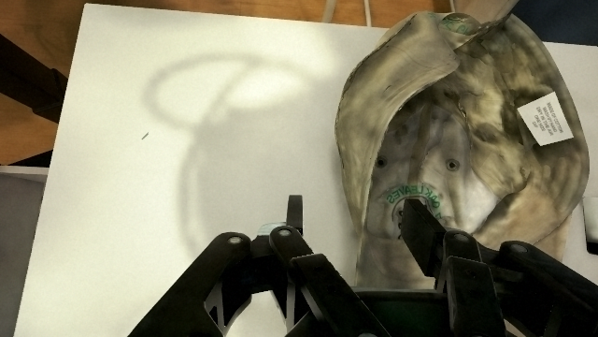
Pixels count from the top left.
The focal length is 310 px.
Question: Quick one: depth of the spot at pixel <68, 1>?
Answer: It's 106.3 cm away.

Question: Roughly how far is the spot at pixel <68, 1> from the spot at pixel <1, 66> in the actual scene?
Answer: Approximately 80.8 cm.

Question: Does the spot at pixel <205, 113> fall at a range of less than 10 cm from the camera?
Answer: no

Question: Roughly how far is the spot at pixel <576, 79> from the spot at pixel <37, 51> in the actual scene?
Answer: Just about 135.9 cm.

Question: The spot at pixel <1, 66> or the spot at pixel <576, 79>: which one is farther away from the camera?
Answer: Farther: the spot at pixel <1, 66>

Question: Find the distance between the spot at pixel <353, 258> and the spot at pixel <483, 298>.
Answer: 14.4 cm

